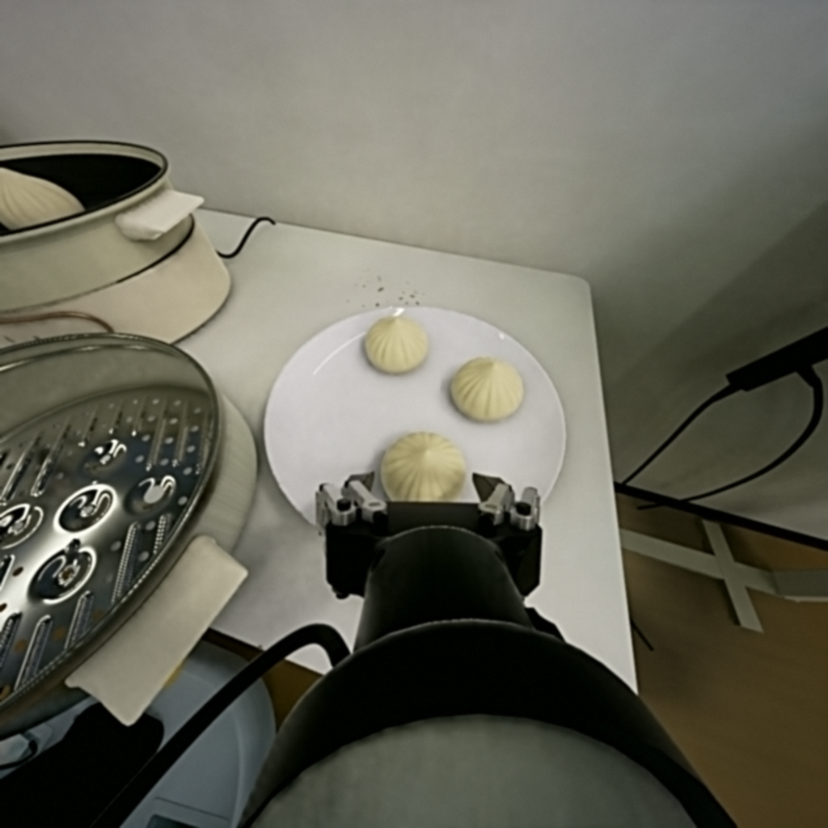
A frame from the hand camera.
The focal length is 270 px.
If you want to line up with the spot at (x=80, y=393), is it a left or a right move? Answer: left
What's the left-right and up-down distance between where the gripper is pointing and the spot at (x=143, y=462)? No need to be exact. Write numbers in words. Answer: twenty-seven centimetres left / zero centimetres up
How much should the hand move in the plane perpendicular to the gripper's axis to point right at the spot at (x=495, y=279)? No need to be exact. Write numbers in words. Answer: thirteen centimetres right / twenty-seven centimetres up
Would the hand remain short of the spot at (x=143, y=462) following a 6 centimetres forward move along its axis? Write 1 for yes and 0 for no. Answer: 0
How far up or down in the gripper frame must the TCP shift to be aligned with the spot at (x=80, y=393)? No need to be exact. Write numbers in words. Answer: seven centimetres up
